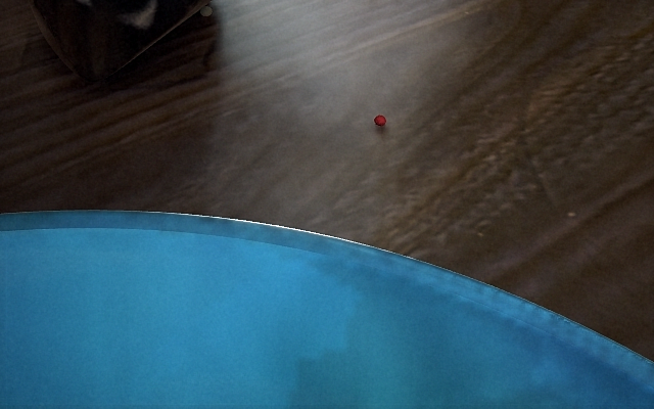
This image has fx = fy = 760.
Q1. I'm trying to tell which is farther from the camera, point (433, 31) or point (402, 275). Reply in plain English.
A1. Point (433, 31) is further away.

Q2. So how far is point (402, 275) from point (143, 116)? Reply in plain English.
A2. Roughly 0.144m in a straight line.

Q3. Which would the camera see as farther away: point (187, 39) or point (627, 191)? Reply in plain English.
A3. Point (187, 39).

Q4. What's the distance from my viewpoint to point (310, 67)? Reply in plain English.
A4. Maybe 0.227m.

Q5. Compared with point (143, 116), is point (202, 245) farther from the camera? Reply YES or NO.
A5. NO.

